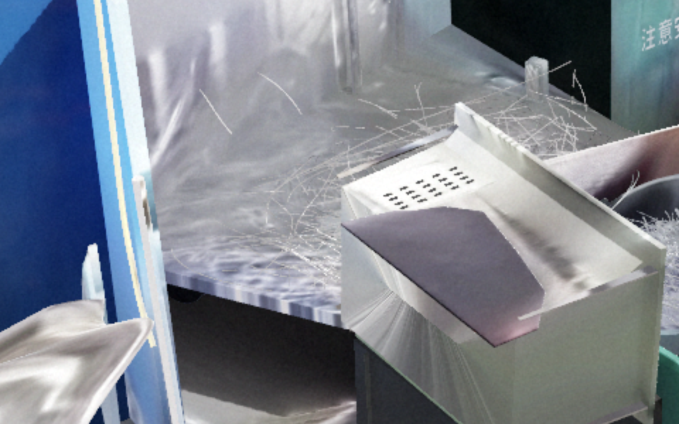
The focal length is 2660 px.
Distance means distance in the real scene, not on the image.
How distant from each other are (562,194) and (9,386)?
1.012 m

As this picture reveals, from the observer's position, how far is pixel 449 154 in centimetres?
478.0

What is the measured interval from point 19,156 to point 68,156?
0.327 feet

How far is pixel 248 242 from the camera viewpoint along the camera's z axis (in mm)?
5294

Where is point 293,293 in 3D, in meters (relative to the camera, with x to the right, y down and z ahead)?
(-0.089, 0.157, 5.141)

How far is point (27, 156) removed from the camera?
187.81 inches

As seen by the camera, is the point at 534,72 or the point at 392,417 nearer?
the point at 392,417

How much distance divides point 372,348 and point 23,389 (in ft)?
2.282

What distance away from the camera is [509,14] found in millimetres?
5824

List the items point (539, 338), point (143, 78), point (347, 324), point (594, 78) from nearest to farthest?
point (539, 338)
point (347, 324)
point (143, 78)
point (594, 78)

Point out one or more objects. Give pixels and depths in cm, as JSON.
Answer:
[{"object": "light grey box", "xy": [592, 341], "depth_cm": 448.4}, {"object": "dark flat sheet", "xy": [487, 289], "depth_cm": 442.1}]

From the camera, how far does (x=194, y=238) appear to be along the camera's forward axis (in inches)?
209.33

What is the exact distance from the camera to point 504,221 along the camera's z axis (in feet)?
15.111

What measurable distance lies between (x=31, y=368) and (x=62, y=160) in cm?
45.6

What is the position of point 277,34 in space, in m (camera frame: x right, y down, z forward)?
(-0.128, -0.370, 5.532)

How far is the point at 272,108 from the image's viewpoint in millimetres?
5604

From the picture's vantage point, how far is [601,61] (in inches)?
219.01

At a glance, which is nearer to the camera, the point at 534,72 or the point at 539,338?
the point at 539,338
